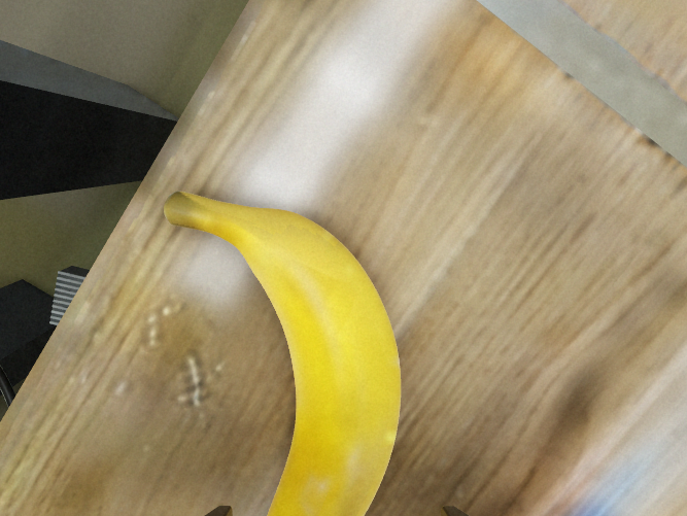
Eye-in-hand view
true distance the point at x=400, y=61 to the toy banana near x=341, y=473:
147 mm
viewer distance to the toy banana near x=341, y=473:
163 mm
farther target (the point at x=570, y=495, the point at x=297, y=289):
The point at x=570, y=495
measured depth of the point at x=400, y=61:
174 mm
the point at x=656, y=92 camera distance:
180 mm
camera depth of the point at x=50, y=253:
1052 mm
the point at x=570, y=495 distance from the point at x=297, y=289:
162 mm
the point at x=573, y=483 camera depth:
214 mm
